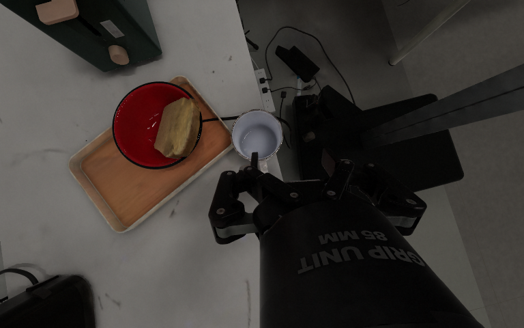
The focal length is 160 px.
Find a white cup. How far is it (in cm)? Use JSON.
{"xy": [250, 139], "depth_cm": 34.8}
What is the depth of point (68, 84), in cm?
36.3
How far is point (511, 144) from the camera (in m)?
0.876
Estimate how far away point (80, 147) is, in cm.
35.2
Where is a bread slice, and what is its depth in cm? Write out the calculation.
Position in the image: (171, 132)
Edge pixels: (171, 157), (186, 99)
Span in the image = √((186 − 171)² + (157 − 99)²) = 60 px
Actual span ≈ 9.9 cm
Distance = focal length × actual span / span in the image = 160 × 9.9 / 60 = 26.4 cm
